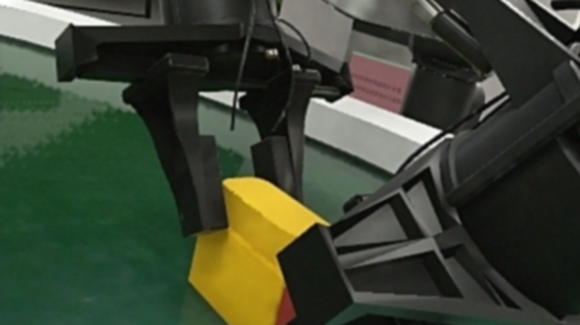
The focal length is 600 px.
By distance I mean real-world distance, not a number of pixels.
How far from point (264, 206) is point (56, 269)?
103 millimetres

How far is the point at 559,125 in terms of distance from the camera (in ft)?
0.470

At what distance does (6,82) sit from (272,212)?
0.389 m

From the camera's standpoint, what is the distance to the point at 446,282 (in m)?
0.149

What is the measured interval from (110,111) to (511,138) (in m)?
0.433

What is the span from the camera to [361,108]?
0.598m

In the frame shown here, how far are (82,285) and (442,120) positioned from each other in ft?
1.631

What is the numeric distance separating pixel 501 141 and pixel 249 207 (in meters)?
0.125

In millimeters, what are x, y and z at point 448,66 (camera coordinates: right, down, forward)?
(177, -108, 669)

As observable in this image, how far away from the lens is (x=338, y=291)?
0.129m

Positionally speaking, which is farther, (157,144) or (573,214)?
(157,144)

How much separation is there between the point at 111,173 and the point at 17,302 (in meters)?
0.158

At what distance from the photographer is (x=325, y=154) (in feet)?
1.840

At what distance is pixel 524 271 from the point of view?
0.520ft

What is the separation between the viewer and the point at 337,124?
0.567 m

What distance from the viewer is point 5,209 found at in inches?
12.60

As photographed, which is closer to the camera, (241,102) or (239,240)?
(239,240)

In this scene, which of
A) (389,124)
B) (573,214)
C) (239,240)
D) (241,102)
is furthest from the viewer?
(389,124)

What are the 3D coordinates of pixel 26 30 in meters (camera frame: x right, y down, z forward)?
(-0.312, -0.156, 0.694)

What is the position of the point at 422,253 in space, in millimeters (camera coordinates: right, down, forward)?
(32, 22, 149)

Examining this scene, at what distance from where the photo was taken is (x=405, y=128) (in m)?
0.556

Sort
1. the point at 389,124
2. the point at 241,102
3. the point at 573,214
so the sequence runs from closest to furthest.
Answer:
the point at 573,214 < the point at 241,102 < the point at 389,124
